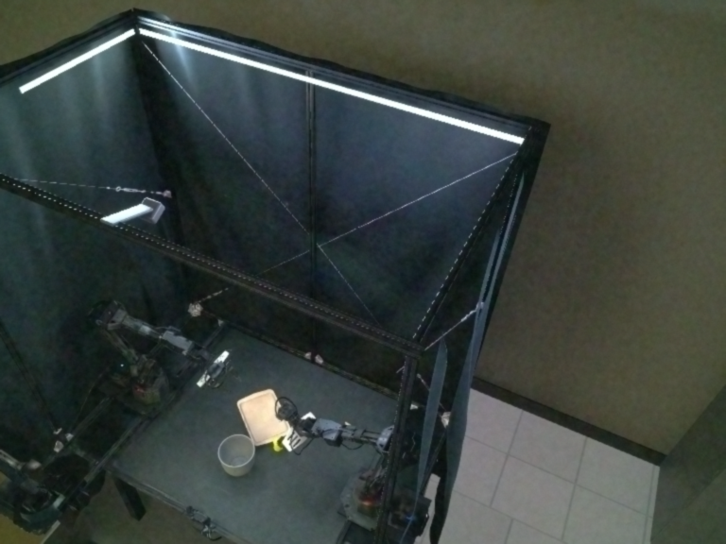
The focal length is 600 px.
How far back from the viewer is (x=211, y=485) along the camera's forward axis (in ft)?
6.833

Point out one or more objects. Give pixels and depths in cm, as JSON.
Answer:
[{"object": "grey round container", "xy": [231, 456], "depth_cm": 214.6}]

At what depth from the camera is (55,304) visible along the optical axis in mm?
2040

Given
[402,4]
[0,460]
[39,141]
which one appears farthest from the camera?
[402,4]

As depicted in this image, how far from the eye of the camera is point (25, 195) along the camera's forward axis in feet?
3.783

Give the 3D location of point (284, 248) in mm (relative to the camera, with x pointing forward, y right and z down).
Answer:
(2146, -281, -83)

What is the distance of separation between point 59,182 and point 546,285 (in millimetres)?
1970

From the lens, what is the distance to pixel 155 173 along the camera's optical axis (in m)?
2.126

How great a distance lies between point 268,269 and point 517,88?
1124mm

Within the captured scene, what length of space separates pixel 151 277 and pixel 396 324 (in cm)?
95.5

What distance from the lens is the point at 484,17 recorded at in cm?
207.9

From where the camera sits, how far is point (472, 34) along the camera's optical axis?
7.002 ft

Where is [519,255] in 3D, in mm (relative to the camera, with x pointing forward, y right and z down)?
(2648, 688, -73)

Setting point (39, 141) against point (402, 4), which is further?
point (402, 4)

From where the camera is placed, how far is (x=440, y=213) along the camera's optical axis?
1.740 metres

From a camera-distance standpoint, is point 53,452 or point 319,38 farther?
point 319,38

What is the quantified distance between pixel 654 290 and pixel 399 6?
150.8cm

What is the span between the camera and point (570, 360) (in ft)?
9.523
